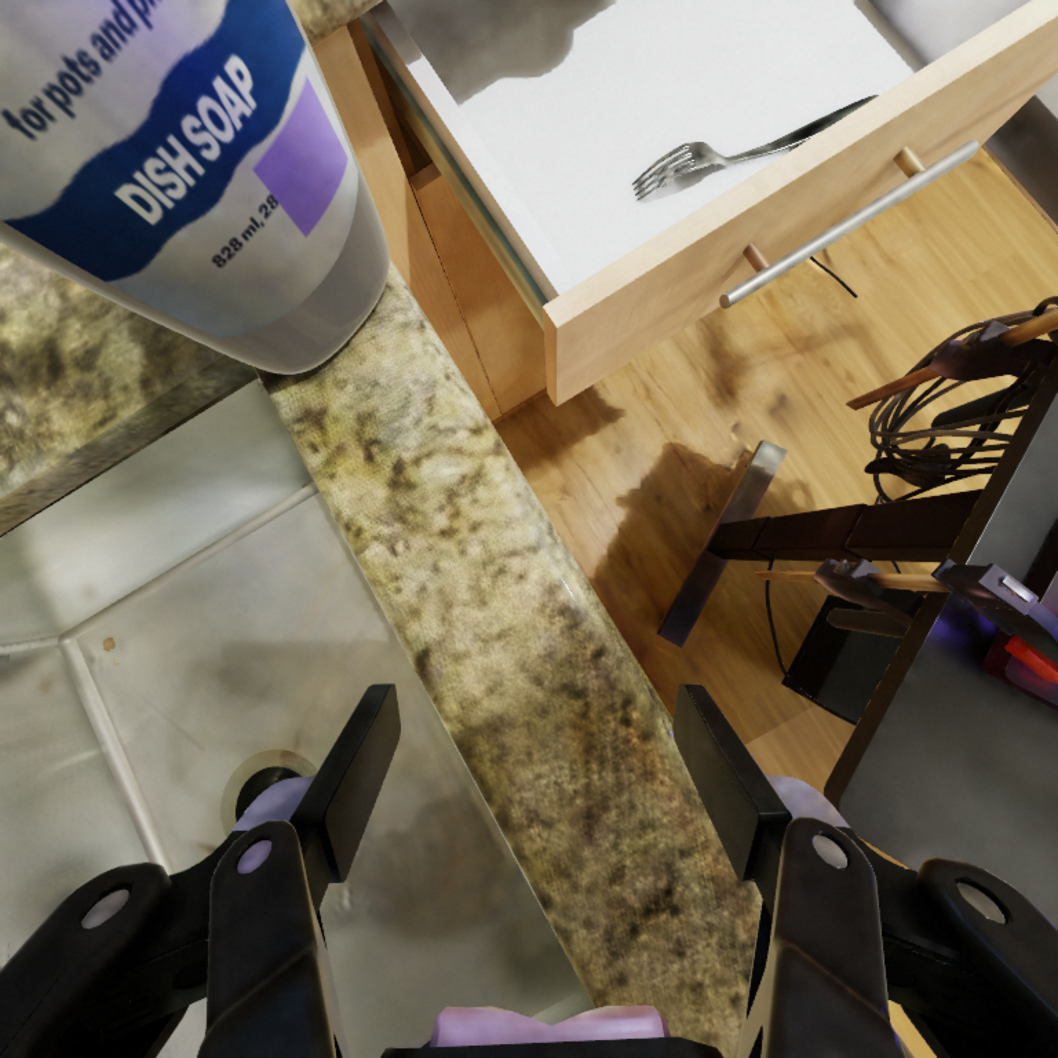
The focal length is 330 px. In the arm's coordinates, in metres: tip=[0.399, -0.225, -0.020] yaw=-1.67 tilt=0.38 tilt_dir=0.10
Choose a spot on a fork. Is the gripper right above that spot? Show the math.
Fork: pixel (695, 150)
Where the gripper would land: (540, 644)
Error right in the picture ≈ 0.128 m
Error up in the picture ≈ 0.383 m
Picture right, in the arm's axes = (cos(yaw), sin(yaw)) = (cos(-1.67), sin(-1.67)) = (-0.099, -0.995)
Picture up, in the arm's axes = (-sin(yaw), cos(yaw)) = (0.995, -0.099)
Move = error right · picture right + error up · picture up = 0.128 · (-0.099, -0.995) + 0.383 · (0.995, -0.099) = (0.368, -0.165) m
Goal = tip + move = (0.399, -0.225) + (0.368, -0.165) = (0.767, -0.390) m
Distance to move = √(0.368² + (-0.165)²) = 0.403 m
Lined up (within 0.02 m)? 0.403 ≥ 0.02, so no
